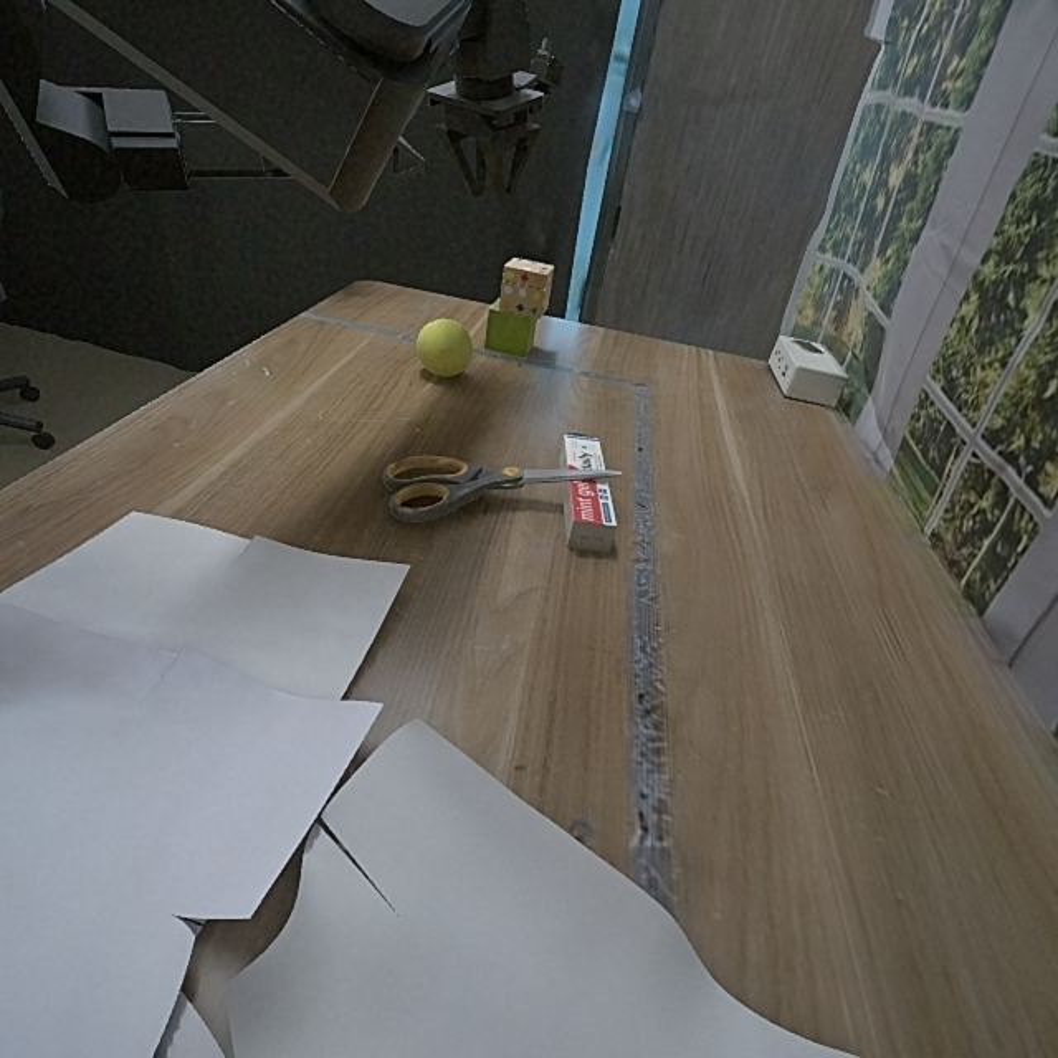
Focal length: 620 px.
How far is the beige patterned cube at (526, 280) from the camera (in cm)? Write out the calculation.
Actual size ≈ 6.6 cm
Edge pixels: (520, 313), (531, 261)
Size in the image = sqrt((531 - 520)^2 + (313 - 261)^2) = 53 px
Depth = focal length * actual size / size in the image = 620 * 6.6 / 53 = 77.2 cm
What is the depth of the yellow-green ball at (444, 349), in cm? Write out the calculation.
Actual size ≈ 6.2 cm
Edge pixels: (444, 319), (444, 376)
Size in the image = 376 - 319 = 57 px
Depth = focal length * actual size / size in the image = 620 * 6.2 / 57 = 67.4 cm
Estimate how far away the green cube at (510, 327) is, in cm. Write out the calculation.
Actual size ≈ 6.5 cm
Edge pixels: (488, 323), (535, 333)
Size in the image = sqrt((535 - 488)^2 + (333 - 323)^2) = 48 px
Depth = focal length * actual size / size in the image = 620 * 6.5 / 48 = 84.0 cm
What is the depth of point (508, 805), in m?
0.279
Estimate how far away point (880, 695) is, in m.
0.415
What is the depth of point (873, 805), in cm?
34.4
